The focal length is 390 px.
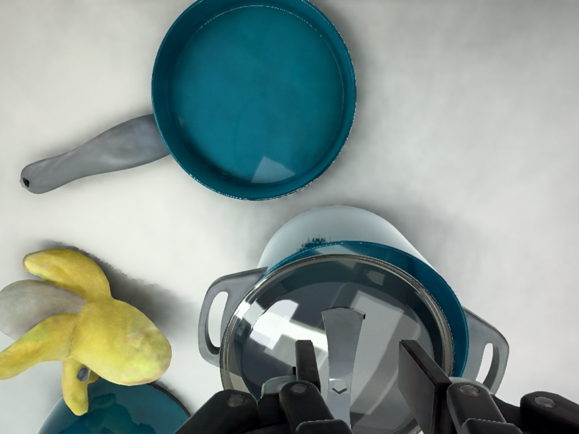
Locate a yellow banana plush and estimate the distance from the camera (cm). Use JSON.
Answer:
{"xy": [79, 305], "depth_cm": 24.1}

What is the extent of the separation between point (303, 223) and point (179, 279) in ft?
0.350

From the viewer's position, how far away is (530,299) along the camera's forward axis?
26.9cm

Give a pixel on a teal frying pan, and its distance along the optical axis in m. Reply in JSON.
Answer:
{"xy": [260, 87], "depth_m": 0.232}

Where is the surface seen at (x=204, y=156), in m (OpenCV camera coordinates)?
(-0.055, -0.038, 0.246)

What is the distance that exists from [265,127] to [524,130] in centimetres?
15.5

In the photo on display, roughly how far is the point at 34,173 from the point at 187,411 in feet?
0.682

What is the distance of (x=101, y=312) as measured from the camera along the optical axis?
24.2 cm

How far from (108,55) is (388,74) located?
17.0 cm

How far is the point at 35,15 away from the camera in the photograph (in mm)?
228

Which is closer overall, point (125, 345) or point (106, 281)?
point (125, 345)

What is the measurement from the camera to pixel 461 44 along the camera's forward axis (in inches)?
8.90

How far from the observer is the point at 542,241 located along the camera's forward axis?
0.844 feet

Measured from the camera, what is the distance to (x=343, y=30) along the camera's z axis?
22.6cm

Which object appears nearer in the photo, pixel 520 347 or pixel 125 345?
pixel 125 345

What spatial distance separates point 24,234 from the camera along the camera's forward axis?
268mm

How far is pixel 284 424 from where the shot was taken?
10.8 centimetres

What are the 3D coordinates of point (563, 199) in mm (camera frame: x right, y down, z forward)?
(170, -11, 249)

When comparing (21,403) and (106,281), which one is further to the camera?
(21,403)
